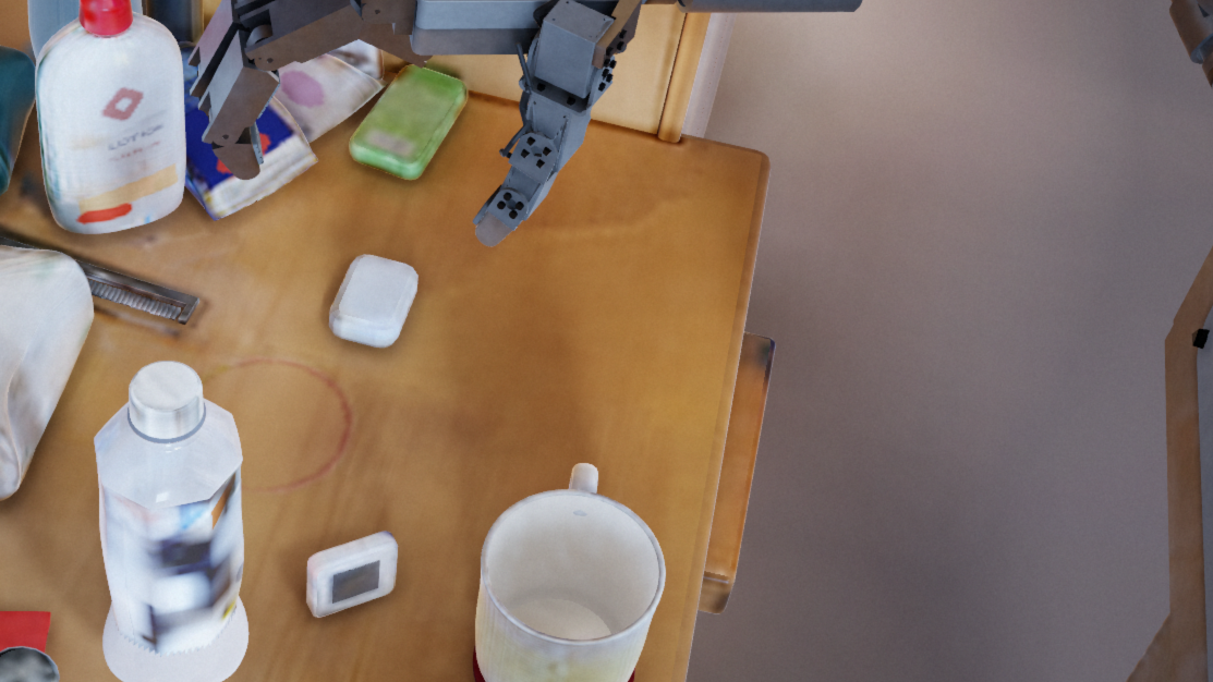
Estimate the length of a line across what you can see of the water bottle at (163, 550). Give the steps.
Real span ≈ 6.1 cm
Opposite edges: (102, 553), (244, 547)
Span in the image = √((244 − 102)² + (553 − 547)²) = 142 px
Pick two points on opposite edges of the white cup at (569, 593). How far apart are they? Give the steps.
Real span ≈ 8.5 cm
Opposite edges: (480, 562), (650, 622)
Span in the image = √((650 − 480)² + (622 − 562)²) = 180 px
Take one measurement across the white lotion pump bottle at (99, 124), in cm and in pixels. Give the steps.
Real span ≈ 8.0 cm
Opposite edges: (39, 130), (185, 116)
Span in the image = √((185 − 39)² + (130 − 116)²) = 147 px
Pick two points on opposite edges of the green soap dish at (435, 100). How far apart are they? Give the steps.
Real span ≈ 4.9 cm
Opposite edges: (377, 101), (441, 141)
Span in the image = √((441 − 377)² + (141 − 101)²) = 75 px
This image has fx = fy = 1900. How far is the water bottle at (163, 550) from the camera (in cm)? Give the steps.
Distance from the camera = focal length × real span ÷ span in the image = 1900 × 6.1 ÷ 142 = 81.6 cm
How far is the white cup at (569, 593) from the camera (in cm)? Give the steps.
Distance from the camera = focal length × real span ÷ span in the image = 1900 × 8.5 ÷ 180 = 89.7 cm
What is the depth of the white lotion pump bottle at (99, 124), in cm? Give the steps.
Distance from the camera = focal length × real span ÷ span in the image = 1900 × 8.0 ÷ 147 = 103.4 cm
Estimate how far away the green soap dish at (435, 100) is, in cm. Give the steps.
Distance from the camera = focal length × real span ÷ span in the image = 1900 × 4.9 ÷ 75 = 124.1 cm
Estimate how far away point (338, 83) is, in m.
1.202
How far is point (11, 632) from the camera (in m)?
0.916
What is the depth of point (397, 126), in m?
1.191
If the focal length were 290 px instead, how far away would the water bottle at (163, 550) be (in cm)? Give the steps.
Distance from the camera = focal length × real span ÷ span in the image = 290 × 6.1 ÷ 142 = 12.5 cm
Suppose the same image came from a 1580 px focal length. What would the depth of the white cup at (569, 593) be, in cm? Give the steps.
Distance from the camera = focal length × real span ÷ span in the image = 1580 × 8.5 ÷ 180 = 74.6 cm
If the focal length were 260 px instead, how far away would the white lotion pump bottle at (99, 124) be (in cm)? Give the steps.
Distance from the camera = focal length × real span ÷ span in the image = 260 × 8.0 ÷ 147 = 14.1 cm
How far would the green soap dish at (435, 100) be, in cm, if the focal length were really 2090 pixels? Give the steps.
Distance from the camera = focal length × real span ÷ span in the image = 2090 × 4.9 ÷ 75 = 136.5 cm
